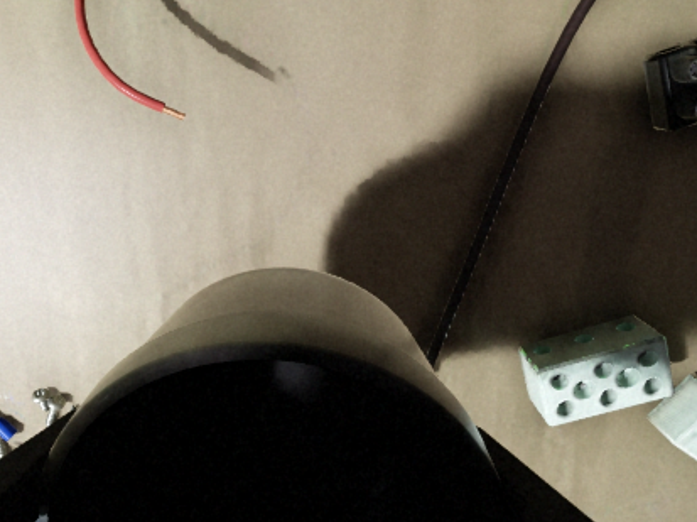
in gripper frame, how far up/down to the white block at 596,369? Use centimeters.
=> 3.0 centimetres down
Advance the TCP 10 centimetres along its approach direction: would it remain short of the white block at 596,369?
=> No
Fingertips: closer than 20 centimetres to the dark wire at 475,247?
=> Yes
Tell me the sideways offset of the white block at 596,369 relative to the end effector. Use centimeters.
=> 9.7 centimetres right
